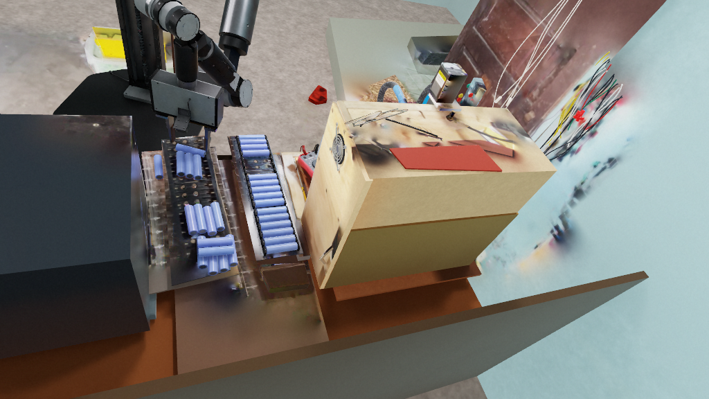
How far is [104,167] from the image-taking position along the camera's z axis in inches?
23.63

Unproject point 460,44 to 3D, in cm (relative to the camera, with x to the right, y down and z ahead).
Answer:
(43.6, -63.9, 158.2)

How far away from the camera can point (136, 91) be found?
1662 millimetres

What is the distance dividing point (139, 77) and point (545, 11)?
1.596 metres

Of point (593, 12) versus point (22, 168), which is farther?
point (593, 12)

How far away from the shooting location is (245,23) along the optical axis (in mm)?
1027

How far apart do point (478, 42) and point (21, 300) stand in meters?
1.541

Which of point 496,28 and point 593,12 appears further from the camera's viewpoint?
point 496,28

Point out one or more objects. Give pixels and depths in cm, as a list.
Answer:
- battery rack (268,164): 99.8 cm
- flat red slab (483,161): 68.5 cm
- welding cables (401,95): 79.8 cm

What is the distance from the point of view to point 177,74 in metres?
0.775

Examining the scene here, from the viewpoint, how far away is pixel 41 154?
584 millimetres

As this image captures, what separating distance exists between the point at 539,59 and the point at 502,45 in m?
0.179

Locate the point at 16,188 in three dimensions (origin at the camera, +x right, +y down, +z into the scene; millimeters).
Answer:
(-474, -15, 539)

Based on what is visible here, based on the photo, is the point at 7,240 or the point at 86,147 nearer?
the point at 7,240

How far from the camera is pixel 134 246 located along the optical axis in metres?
0.577

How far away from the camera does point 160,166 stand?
0.910 meters

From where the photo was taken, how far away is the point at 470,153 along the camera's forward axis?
27.17 inches

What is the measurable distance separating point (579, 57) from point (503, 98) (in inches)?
11.32
